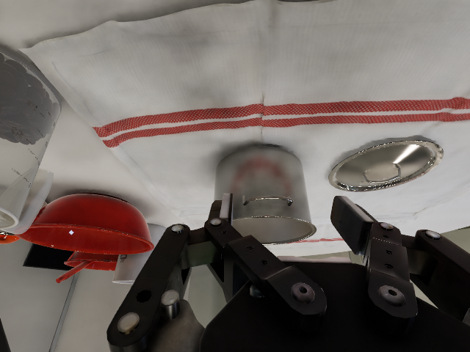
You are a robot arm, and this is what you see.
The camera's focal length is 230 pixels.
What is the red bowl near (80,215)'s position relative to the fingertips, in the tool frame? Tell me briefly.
0.207 m left, 0.052 m down and 0.068 m forward, gripper frame.
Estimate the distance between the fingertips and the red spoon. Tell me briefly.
Estimated at 0.429 m.
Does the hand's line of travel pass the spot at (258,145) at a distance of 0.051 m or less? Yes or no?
yes
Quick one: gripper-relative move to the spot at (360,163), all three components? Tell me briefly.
Shift 0.089 m right, 0.011 m up and 0.061 m forward.
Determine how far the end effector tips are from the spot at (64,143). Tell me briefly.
0.198 m away.
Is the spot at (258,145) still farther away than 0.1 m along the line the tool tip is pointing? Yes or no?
no
